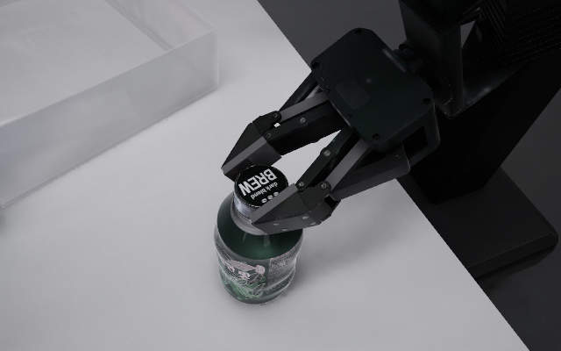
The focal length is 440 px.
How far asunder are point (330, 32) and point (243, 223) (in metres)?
1.816

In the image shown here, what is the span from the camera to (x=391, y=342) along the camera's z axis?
1.219ft

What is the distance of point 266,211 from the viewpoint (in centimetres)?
27.5

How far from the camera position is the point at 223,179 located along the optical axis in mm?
459

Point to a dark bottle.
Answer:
(264, 267)

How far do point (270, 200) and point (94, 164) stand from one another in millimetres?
263

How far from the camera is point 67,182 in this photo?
0.442m

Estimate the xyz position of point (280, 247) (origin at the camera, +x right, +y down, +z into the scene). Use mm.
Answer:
(0, 51, 312)

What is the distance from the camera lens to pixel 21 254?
0.393 m

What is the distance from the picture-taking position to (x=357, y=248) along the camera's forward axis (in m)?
0.423

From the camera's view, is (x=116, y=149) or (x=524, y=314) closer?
(x=116, y=149)

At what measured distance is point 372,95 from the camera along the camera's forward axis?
0.852ft

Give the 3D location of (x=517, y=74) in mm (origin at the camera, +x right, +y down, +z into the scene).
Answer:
(437, -187, 807)

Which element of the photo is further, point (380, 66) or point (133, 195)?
point (133, 195)

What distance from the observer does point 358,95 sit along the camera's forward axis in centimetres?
26.3

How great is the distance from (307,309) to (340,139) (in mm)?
178

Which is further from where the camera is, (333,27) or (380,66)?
(333,27)

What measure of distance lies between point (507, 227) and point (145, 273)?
1.024 meters
